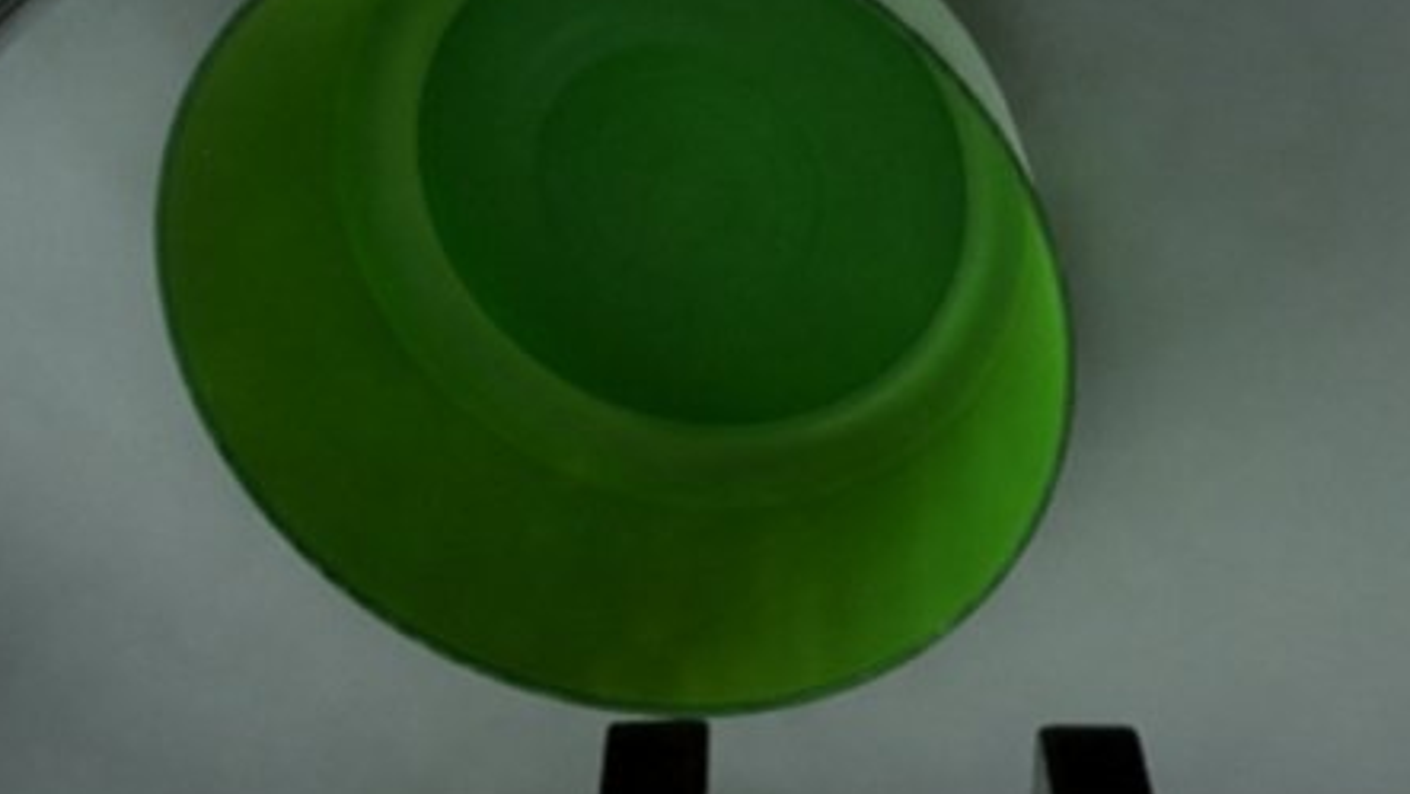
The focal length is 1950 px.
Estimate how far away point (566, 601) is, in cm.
28.5
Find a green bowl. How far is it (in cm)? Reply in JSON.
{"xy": [645, 189], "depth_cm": 28.3}
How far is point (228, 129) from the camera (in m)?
0.255
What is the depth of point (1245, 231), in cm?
27.0
